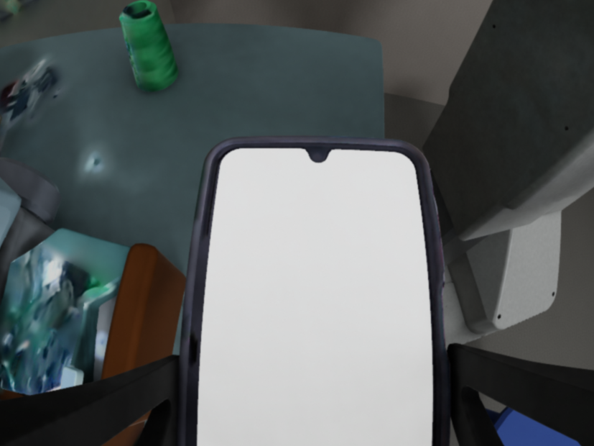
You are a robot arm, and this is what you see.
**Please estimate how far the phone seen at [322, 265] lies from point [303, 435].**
about 49 mm

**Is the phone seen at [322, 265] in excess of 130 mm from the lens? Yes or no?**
no

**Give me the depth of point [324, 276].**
about 100 mm

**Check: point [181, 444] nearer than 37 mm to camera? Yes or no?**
no

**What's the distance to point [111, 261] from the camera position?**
about 207 mm

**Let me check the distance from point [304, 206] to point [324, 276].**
about 23 mm

